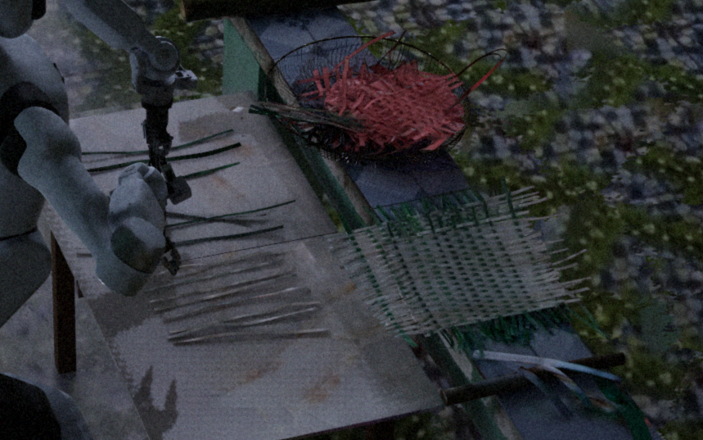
Seen from the camera, the green pole at 189,9 lies further off than the spot at 162,356 by about 0.72 m.
In terms of distance to the camera, between the brown stick at 467,396 and the spot at 628,224 the larger belongs to the spot at 628,224.
The estimated depth of the spot at 539,61 from the camera is 6.12 m.
The distance between the lens and the spot at 390,260 is 4.18 m.
Straight-line distance, the brown stick at 467,396 to the green pole at 189,9: 1.40 m.
